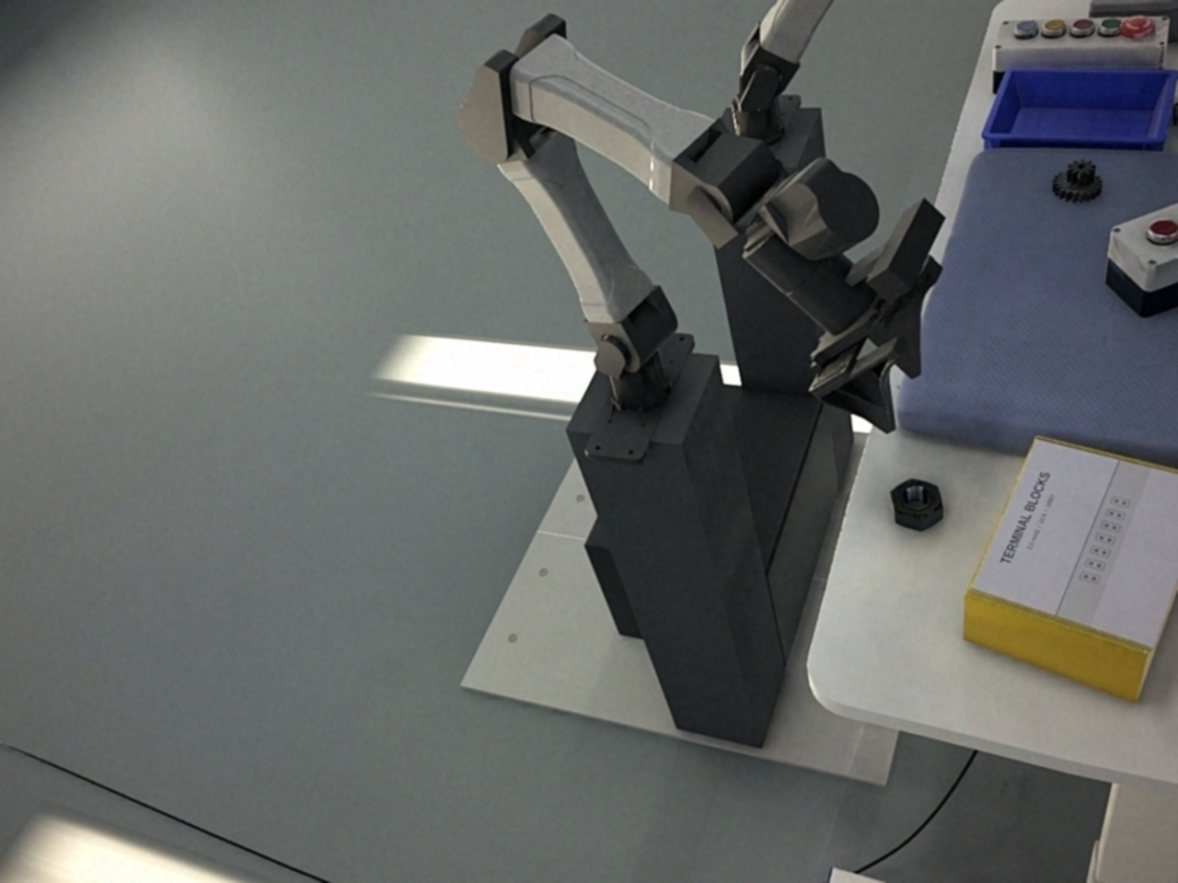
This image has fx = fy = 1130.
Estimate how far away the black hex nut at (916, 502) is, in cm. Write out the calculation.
Real size ≈ 5.5 cm
Edge pixels: (911, 478), (922, 531)
Size in pixels = √((922 - 911)² + (531 - 478)²) = 54 px
Depth = focal length · real size / size in pixels = 1130 · 5.5 / 54 = 115.1 cm
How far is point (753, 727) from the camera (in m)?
1.682
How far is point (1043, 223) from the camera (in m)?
1.259
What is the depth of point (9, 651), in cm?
225.8
